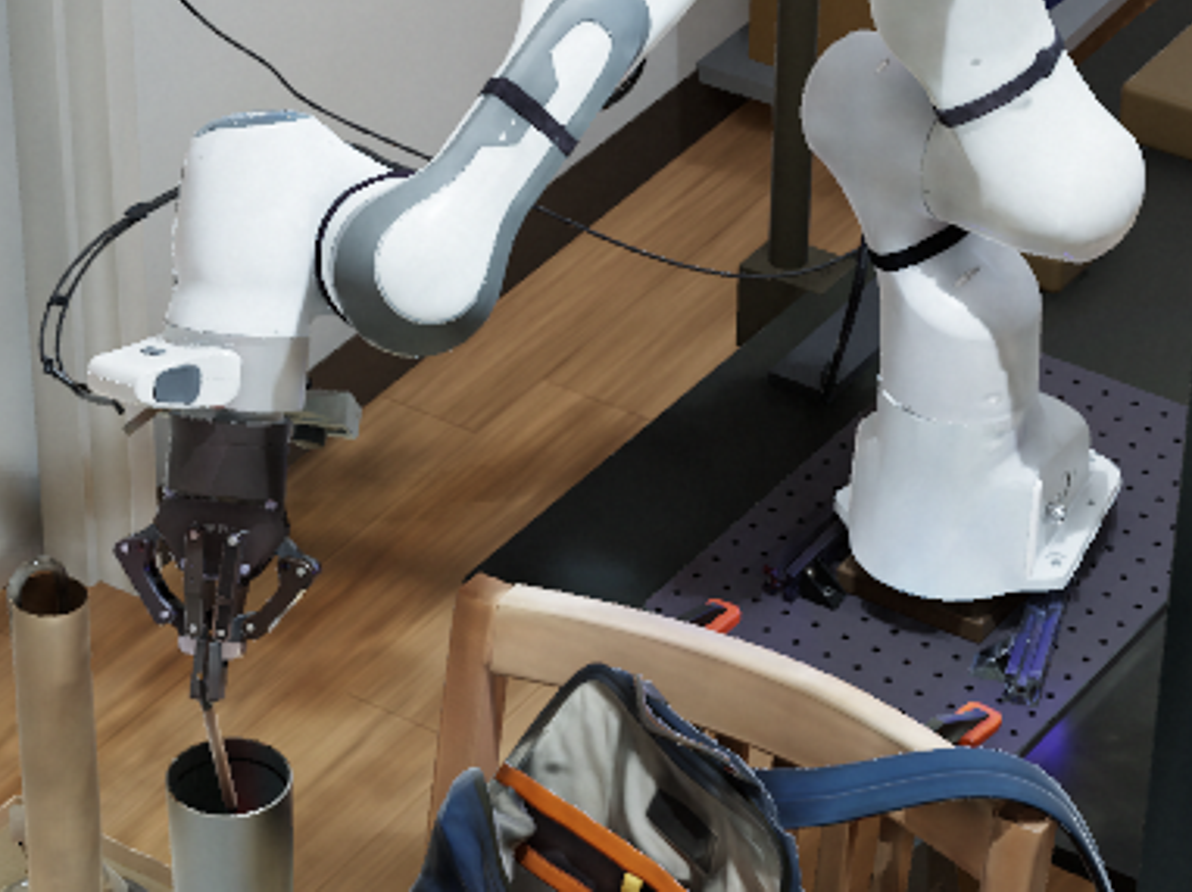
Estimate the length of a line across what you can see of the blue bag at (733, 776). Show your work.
Physical span ≈ 38.5 cm
Opposite edges: (462, 776), (1048, 776)
Span in the image = 1048 - 462 = 586 px
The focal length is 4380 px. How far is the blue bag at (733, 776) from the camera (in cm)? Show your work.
Depth = focal length * physical span / span in the image = 4380 * 38.5 / 586 = 287.8 cm
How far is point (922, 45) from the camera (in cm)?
285.6
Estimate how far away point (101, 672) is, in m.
4.399
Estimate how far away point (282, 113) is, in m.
2.628
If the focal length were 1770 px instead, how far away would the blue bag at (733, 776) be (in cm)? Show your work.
Depth = focal length * physical span / span in the image = 1770 * 38.5 / 586 = 116.3 cm
